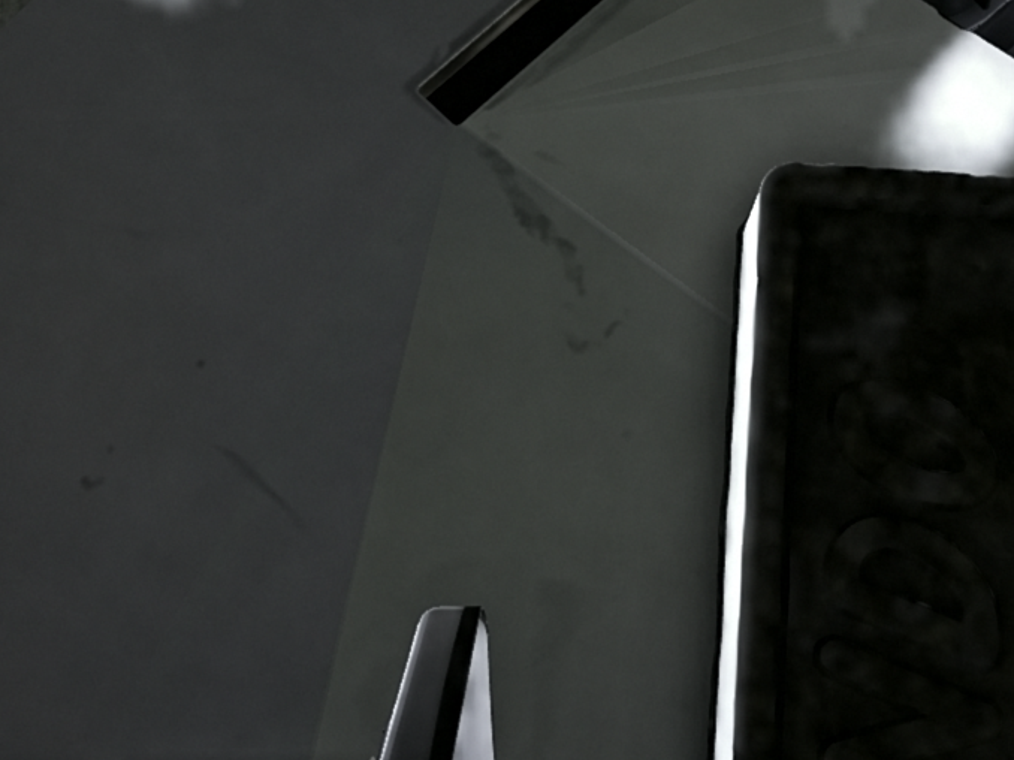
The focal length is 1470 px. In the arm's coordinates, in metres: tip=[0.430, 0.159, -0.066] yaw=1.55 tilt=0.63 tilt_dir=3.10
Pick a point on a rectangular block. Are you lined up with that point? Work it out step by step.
Rectangular block: at (947, 486)
Where the gripper would land if lowered vertically: (871, 665)
Offset right in the picture ≈ 0.011 m
Offset up in the picture ≈ 0.022 m
Picture right, in the arm's axes = (cos(yaw), sin(yaw)) = (cos(1.55), sin(1.55)) = (0.021, 1.000)
Picture up, in the arm's axes = (-sin(yaw), cos(yaw)) = (-1.000, 0.021)
Move = offset right × picture right + offset up × picture up = 0.011 × (0.021, 1.000) + 0.022 × (-1.000, 0.021) = (-0.022, 0.011) m
New position = tip + move = (0.430, 0.159) + (-0.022, 0.011) = (0.408, 0.170) m
Length of the move = √((-0.022)² + 0.011²) = 0.025 m
Lined up (within 0.02 m)? 0.025 ≥ 0.02, so no
